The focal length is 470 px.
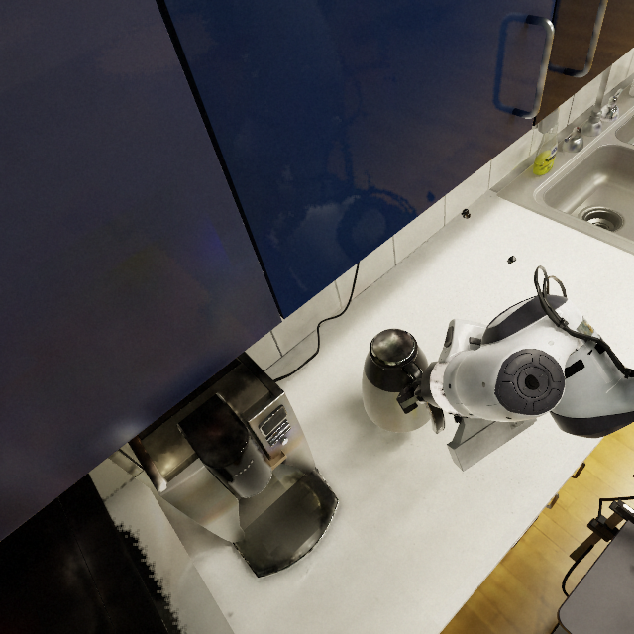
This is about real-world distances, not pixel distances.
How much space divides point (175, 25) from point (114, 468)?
778 mm

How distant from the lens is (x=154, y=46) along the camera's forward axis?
277 mm

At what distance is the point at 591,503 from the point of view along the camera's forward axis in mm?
1618

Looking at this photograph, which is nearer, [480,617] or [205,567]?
[205,567]

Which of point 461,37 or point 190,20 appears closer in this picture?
point 190,20

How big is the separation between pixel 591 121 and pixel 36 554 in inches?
68.51

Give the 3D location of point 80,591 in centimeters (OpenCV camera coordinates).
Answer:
(-29.8, 34.7, 59.4)

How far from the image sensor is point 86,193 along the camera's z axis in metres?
0.296

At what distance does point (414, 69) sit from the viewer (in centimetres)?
42.6

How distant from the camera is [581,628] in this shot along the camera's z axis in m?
0.746

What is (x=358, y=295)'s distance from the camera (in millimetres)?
1250

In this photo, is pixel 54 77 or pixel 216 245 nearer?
pixel 54 77

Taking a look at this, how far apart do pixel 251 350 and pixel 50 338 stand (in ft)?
2.461

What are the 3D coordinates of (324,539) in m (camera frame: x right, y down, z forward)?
(0.014, 0.421, 0.890)

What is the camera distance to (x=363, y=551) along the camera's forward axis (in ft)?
2.839

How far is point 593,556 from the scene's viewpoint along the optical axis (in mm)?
1523

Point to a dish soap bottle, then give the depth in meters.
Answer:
(551,142), 1.324 meters

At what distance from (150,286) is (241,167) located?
0.378ft
